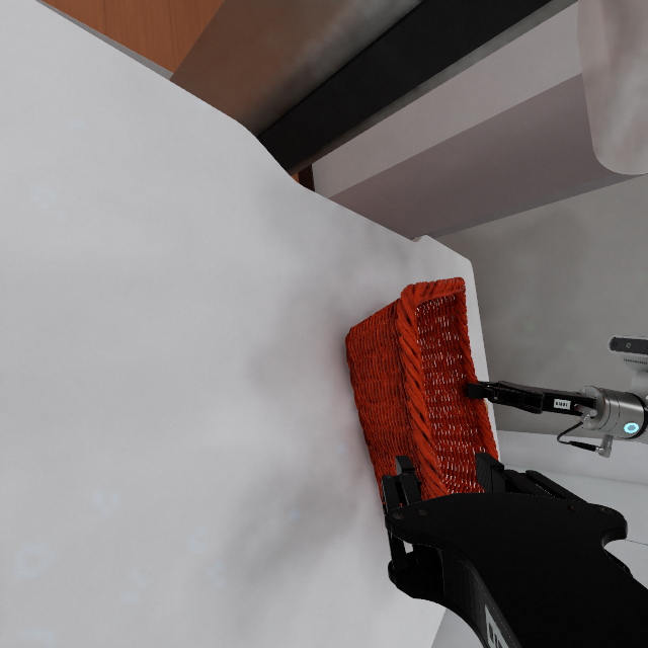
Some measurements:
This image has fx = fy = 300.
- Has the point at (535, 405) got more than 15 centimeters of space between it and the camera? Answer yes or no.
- yes
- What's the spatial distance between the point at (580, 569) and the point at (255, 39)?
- about 50.3 centimeters
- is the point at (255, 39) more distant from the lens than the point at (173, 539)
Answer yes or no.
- yes
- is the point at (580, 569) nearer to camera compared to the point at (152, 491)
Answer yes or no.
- yes
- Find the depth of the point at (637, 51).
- about 16.2 centimeters
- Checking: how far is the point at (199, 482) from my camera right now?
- about 17.7 centimeters
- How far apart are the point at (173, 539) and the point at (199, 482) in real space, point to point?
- about 2.9 centimeters
